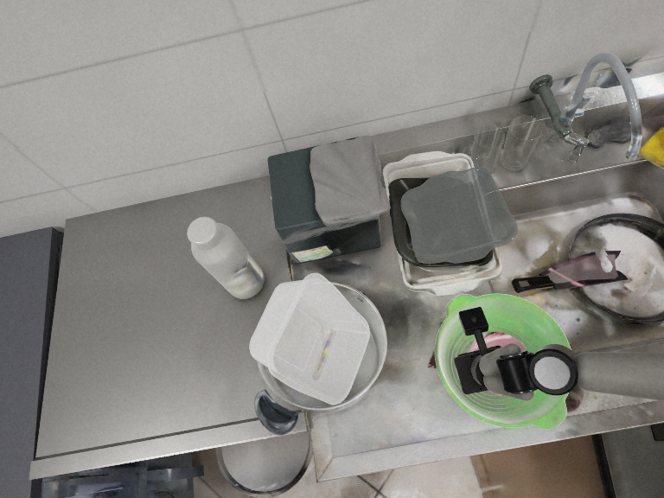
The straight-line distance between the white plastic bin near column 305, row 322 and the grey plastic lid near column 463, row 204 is 442mm.
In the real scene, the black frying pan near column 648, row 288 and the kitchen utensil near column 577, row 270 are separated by 168mm, point to point.
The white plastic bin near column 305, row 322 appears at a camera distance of 983mm.
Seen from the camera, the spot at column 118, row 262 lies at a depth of 1193mm.
